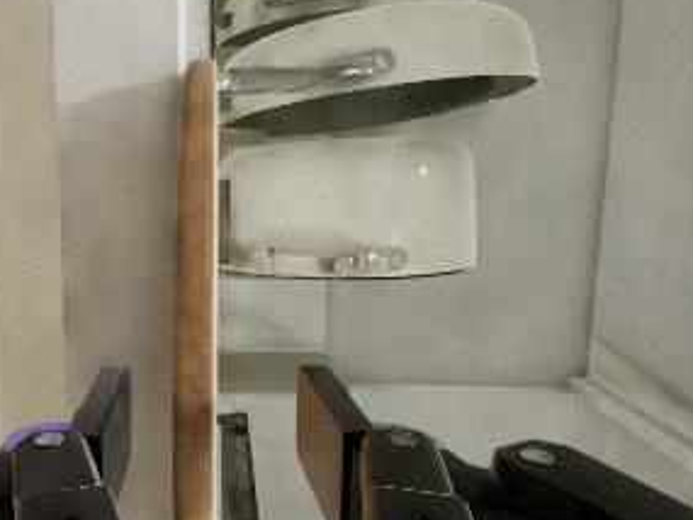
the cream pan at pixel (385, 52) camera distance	19.6 inches
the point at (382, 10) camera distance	20.0 inches
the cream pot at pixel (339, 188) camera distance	21.4 inches
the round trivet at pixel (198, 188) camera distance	5.2 inches
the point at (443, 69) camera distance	20.0 inches
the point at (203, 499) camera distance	4.9 inches
